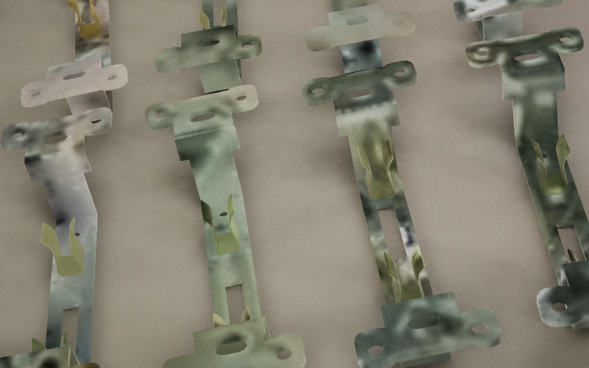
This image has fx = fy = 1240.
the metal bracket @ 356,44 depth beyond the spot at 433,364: 3 inches
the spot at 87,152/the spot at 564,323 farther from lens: The spot at 87,152
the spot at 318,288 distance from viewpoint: 12 inches
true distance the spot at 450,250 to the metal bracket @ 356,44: 3 inches
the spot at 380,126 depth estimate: 13 inches
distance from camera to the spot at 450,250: 12 inches
